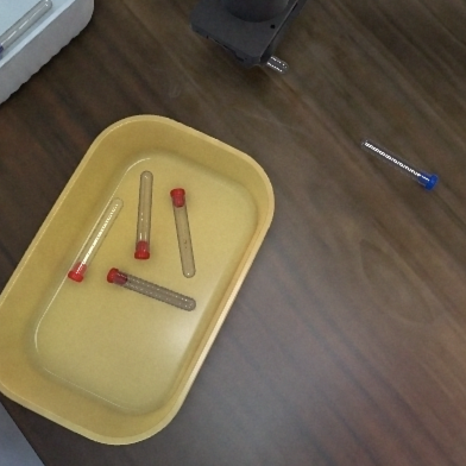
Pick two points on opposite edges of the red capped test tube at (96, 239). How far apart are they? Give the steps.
Real size ≈ 7.4 cm
Edges: (77, 273), (120, 198)
Apparent size = √((120 − 77)² + (273 − 198)²) = 86 px
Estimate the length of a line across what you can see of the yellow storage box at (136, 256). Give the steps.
Real size ≈ 25.1 cm
Edges: (54, 421), (199, 132)
Apparent size = √((199 − 54)² + (421 − 132)²) = 323 px
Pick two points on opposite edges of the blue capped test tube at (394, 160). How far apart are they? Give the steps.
Real size ≈ 7.5 cm
Edges: (360, 139), (429, 181)
Apparent size = √((429 − 360)² + (181 − 139)²) = 81 px
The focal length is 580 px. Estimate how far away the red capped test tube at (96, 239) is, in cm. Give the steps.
Distance from the camera = focal length × real size ÷ apparent size = 580 × 7.4 ÷ 86 = 49.9 cm
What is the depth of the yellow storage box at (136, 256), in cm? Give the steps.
Distance from the camera = focal length × real size ÷ apparent size = 580 × 25.1 ÷ 323 = 45.1 cm
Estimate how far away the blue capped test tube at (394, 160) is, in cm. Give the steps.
Distance from the camera = focal length × real size ÷ apparent size = 580 × 7.5 ÷ 81 = 53.7 cm
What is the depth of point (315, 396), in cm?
50.1
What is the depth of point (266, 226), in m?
0.469
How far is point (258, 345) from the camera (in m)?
0.509
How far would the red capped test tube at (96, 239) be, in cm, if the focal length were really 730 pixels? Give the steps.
Distance from the camera = focal length × real size ÷ apparent size = 730 × 7.4 ÷ 86 = 62.8 cm
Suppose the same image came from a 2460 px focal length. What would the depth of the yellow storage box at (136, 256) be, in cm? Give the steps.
Distance from the camera = focal length × real size ÷ apparent size = 2460 × 25.1 ÷ 323 = 191.2 cm
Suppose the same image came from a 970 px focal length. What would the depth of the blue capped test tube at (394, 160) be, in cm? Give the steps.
Distance from the camera = focal length × real size ÷ apparent size = 970 × 7.5 ÷ 81 = 89.8 cm
